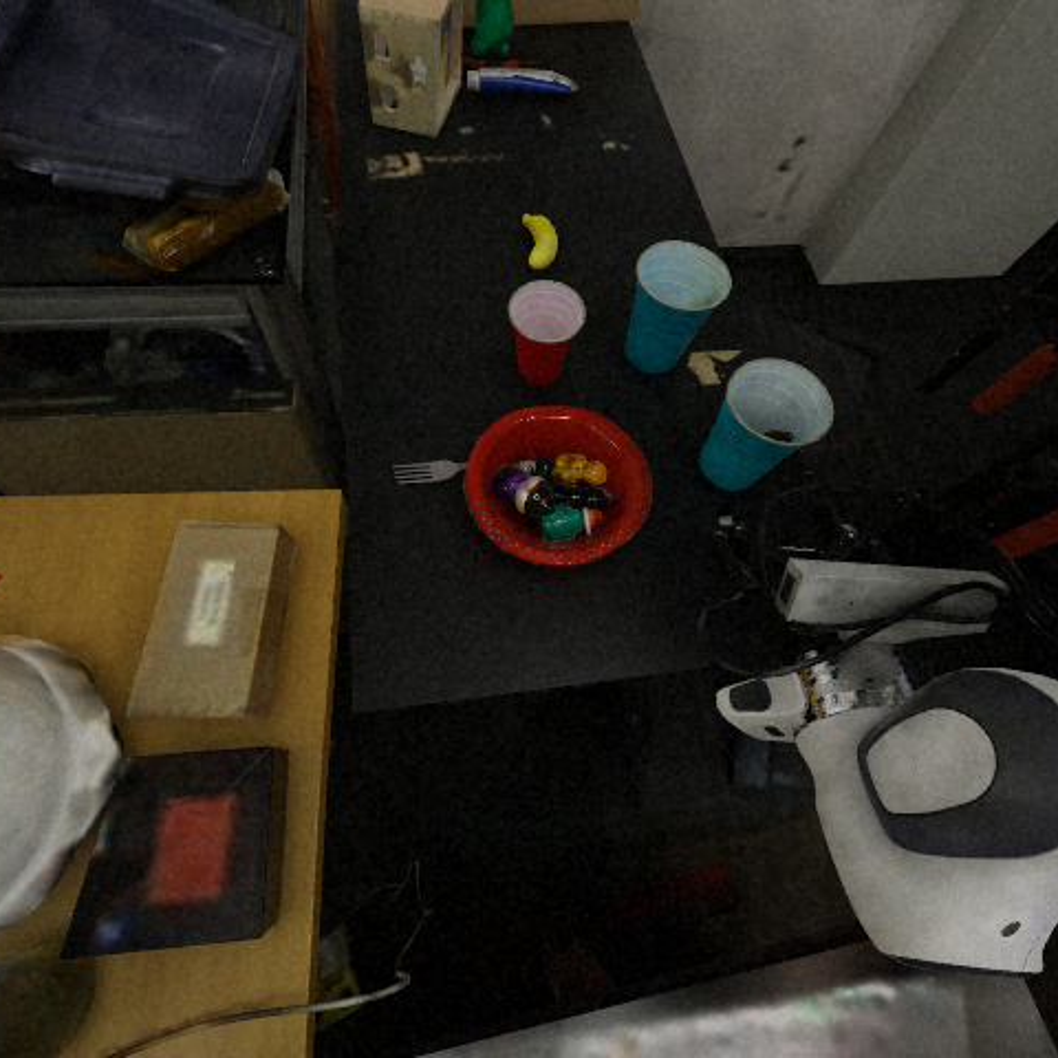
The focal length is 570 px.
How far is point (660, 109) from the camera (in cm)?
88.8
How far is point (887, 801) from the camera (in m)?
0.307
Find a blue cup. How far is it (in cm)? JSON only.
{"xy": [743, 455], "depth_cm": 54.4}
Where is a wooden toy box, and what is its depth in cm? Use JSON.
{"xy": [411, 27], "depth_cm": 71.1}
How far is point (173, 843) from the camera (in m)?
0.380
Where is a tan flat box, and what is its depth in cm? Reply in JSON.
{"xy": [217, 644], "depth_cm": 44.4}
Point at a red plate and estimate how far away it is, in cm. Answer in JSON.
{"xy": [536, 424], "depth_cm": 58.2}
